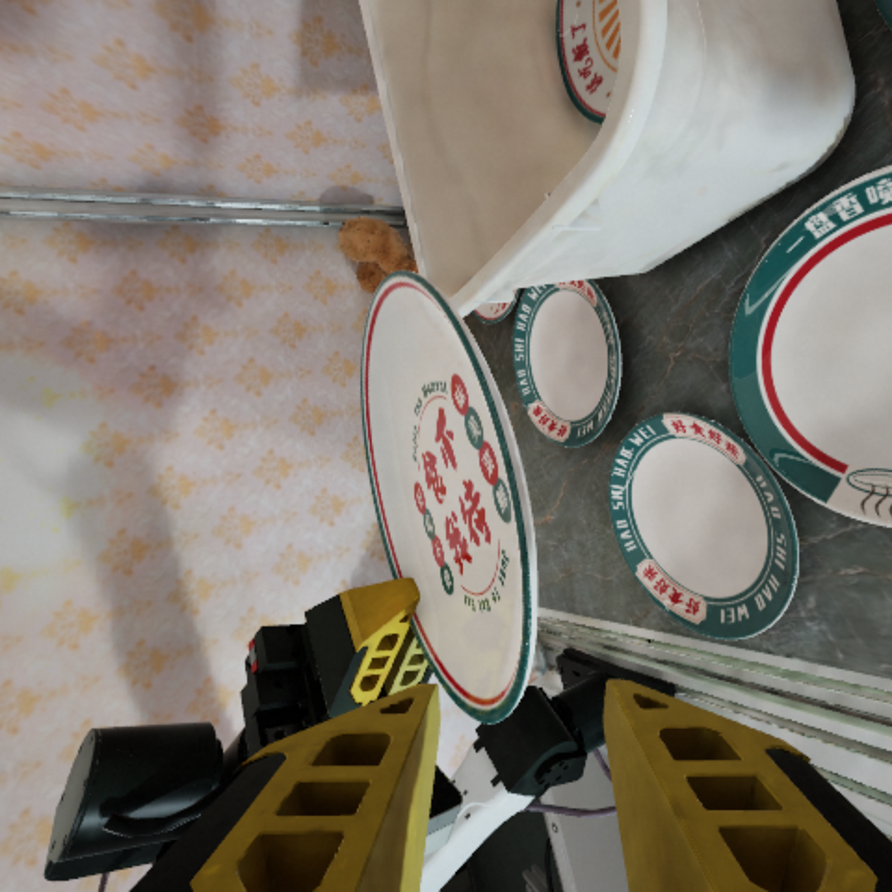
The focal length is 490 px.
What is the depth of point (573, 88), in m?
0.40
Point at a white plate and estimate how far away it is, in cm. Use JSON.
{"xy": [459, 506], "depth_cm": 20.6}
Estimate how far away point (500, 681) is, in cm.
17.4
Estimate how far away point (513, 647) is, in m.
0.17
